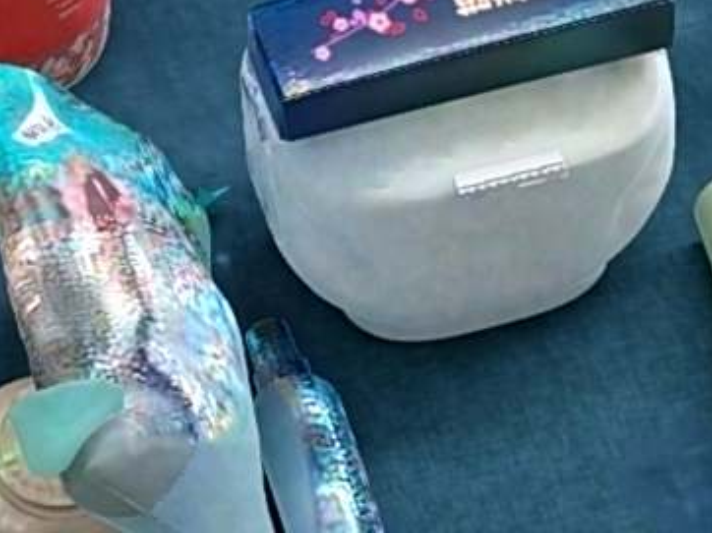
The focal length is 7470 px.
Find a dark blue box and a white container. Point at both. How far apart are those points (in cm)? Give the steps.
Dark blue box: pixel (392, 12), depth ≈ 291.2 cm
White container: pixel (498, 221), depth ≈ 294.6 cm
Gap across the image ≈ 9.3 cm
Depth gap = 294.6 − 291.2 = 3.4 cm
Total distance = √(gap across the image² + depth gap²) = √(9.3² + 3.4²) = 9.9 cm
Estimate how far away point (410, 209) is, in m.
2.922
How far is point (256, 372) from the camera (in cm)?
296.3
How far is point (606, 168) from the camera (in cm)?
294.3
